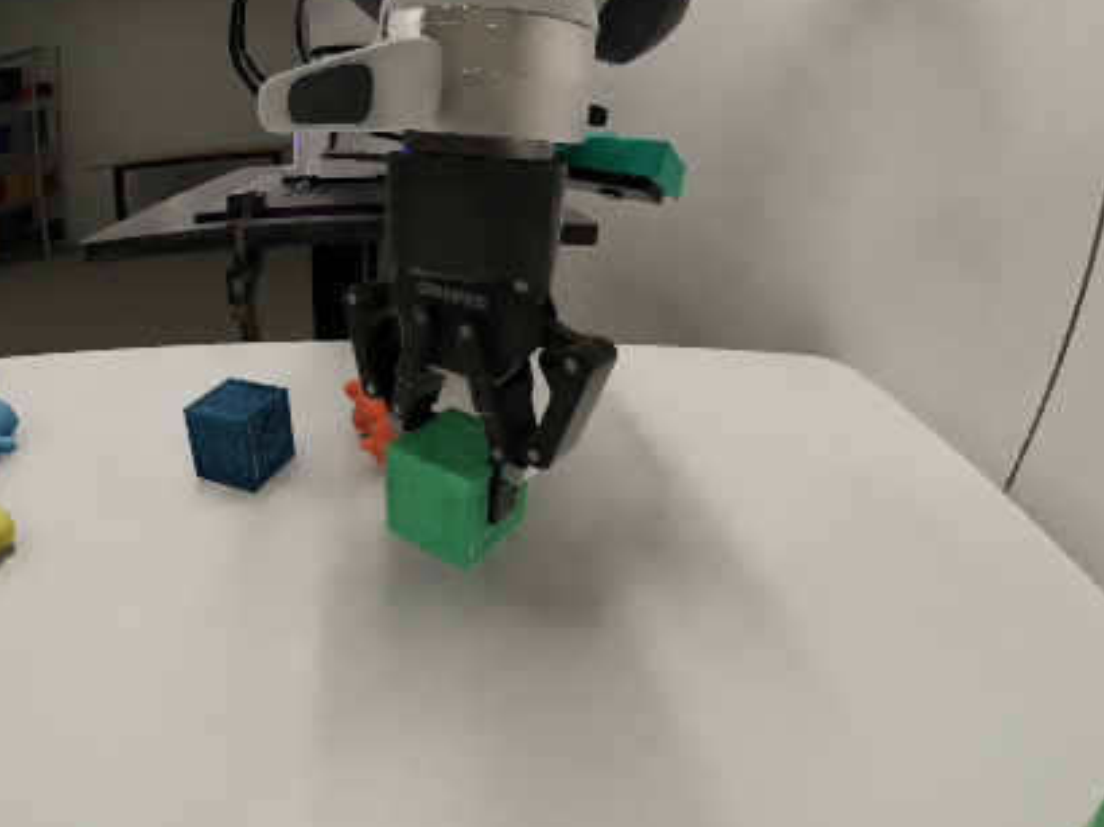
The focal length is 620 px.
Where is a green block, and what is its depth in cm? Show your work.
Pixel: (421, 497)
Edge pixels: (404, 432), (490, 549)
Apparent size = √((490 - 404)² + (549 - 432)²) = 145 px
Actual size ≈ 7.3 cm
Depth = focal length · actual size / apparent size = 620 · 7.3 / 145 = 31.2 cm
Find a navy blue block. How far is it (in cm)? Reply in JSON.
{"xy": [238, 418], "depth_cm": 36.8}
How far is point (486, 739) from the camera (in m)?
0.254
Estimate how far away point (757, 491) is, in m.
0.443
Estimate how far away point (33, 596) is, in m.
0.285
